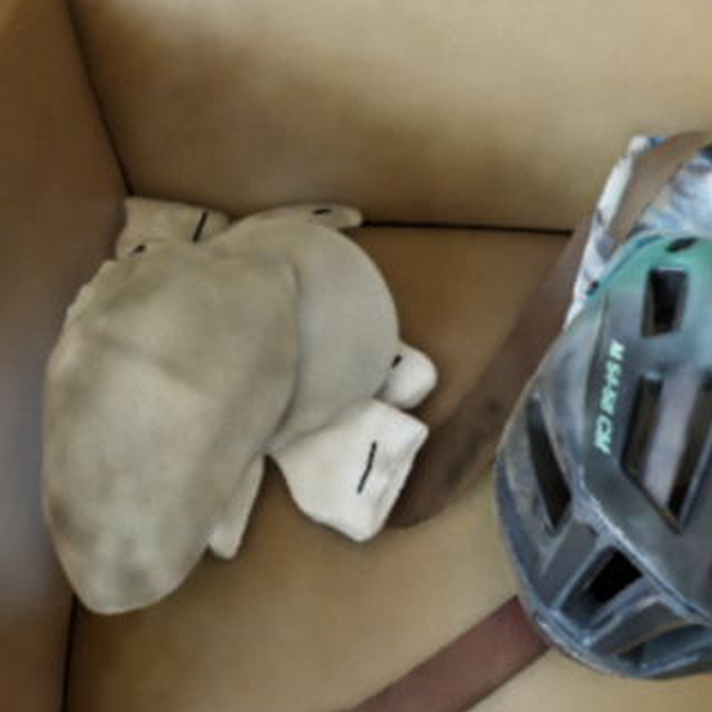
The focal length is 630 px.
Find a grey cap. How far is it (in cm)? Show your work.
Location: (170, 350)
Opposite edges: (99, 302), (254, 459)
Apparent size = √((254 − 99)² + (459 − 302)²) = 221 px
Physical size ≈ 12.9 cm
Depth = focal length × physical size ÷ apparent size = 630 × 12.9 ÷ 221 = 36.8 cm
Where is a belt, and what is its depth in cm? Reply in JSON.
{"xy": [445, 701], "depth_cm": 34.9}
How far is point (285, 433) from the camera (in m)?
0.395
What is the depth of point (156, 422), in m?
0.316
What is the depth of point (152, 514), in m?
0.313
